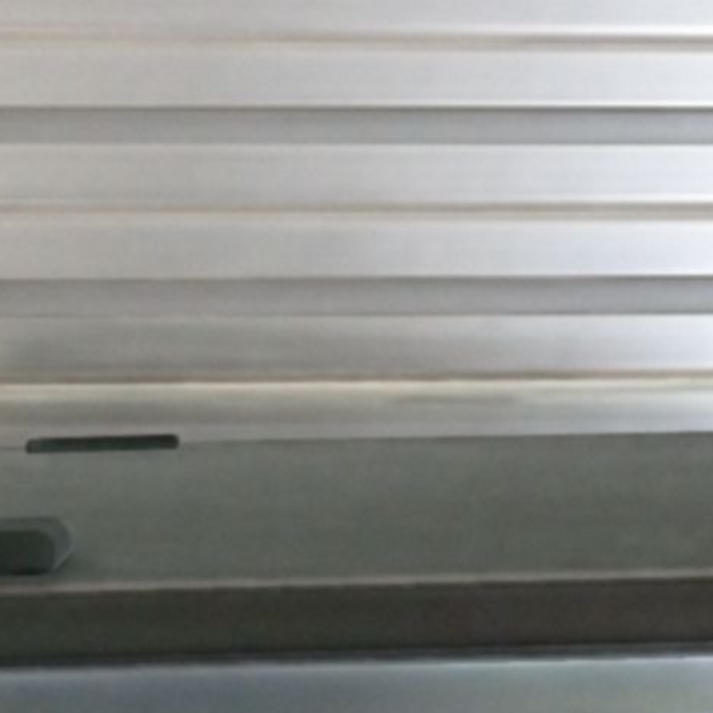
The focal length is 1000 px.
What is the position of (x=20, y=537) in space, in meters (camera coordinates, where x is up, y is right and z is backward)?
(-0.012, -0.021, -0.062)

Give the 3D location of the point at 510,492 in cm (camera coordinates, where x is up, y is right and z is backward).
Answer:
(-1.5, 1.7, -11.0)

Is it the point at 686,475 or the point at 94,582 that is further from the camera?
the point at 686,475

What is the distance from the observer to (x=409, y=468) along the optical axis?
0.14 metres

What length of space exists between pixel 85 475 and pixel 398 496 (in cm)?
5.2

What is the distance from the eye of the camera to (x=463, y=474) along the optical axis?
0.13 meters

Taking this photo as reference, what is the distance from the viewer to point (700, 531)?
80 millimetres

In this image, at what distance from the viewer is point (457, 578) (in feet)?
0.20

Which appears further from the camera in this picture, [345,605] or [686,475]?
[686,475]

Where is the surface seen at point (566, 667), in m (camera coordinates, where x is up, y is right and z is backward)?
(-0.018, 0.012, -0.058)

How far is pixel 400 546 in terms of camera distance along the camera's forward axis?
7.3 cm

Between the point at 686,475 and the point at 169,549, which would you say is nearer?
the point at 169,549

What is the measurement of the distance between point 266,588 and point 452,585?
11 millimetres

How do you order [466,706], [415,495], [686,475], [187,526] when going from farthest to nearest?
[686,475] → [415,495] → [187,526] → [466,706]

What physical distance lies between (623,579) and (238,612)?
0.075 feet

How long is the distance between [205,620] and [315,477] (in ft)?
0.24

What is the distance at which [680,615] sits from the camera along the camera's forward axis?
0.06m

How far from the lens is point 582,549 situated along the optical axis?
0.234 ft

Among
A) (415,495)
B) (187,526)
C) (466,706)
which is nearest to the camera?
(466,706)

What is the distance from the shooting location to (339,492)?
11.1cm

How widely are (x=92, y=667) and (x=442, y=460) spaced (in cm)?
10.6

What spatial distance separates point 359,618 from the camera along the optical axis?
58mm
